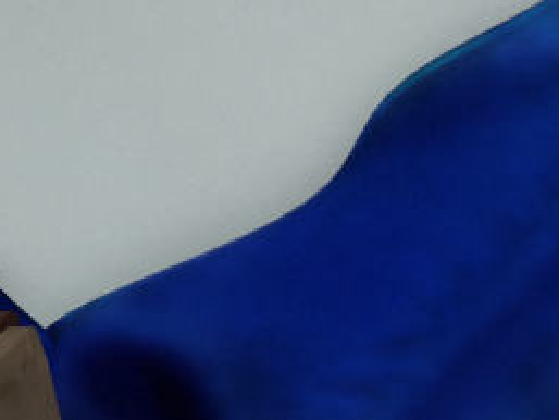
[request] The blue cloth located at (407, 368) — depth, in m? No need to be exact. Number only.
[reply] 0.14
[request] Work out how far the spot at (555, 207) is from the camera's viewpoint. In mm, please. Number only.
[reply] 141
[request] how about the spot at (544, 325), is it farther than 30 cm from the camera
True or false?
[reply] False.
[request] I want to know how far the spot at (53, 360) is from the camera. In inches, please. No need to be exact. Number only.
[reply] 6
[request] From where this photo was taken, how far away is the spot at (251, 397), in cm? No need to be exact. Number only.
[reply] 14
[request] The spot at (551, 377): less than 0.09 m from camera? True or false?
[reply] False.
